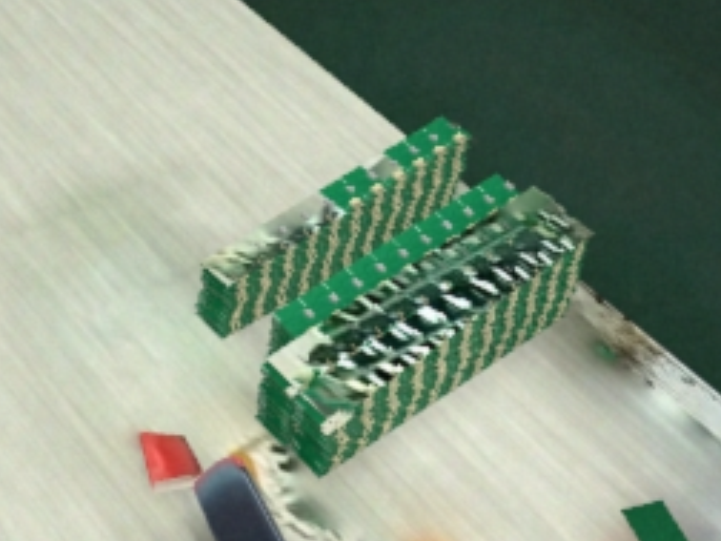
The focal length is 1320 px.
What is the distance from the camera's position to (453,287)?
0.894 meters

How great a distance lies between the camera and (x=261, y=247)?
91.2cm

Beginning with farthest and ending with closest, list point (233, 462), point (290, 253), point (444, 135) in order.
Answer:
1. point (444, 135)
2. point (290, 253)
3. point (233, 462)

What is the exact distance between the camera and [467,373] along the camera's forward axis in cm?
92.4

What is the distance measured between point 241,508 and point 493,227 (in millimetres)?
284

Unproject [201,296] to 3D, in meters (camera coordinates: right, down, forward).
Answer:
(-0.111, 0.018, 0.924)

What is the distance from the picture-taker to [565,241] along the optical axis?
924mm

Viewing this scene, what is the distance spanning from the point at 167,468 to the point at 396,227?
279mm

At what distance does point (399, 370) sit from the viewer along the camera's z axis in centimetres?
84.1

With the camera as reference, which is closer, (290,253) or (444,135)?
(290,253)

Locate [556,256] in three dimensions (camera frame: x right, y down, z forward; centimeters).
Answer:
(13.6, -1.0, 91.4)

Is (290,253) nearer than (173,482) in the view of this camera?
No

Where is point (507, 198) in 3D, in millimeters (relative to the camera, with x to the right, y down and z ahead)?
(109, -53, 972)

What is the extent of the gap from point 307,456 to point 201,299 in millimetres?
143

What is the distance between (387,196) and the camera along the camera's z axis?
96.8 cm

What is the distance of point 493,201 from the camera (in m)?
0.968

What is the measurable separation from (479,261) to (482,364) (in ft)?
0.242

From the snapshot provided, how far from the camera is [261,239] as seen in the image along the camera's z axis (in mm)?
919

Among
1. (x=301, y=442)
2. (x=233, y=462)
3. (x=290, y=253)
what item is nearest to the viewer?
(x=233, y=462)

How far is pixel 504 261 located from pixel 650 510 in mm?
189

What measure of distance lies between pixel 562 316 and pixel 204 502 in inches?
12.90

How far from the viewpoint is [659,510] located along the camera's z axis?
863 millimetres
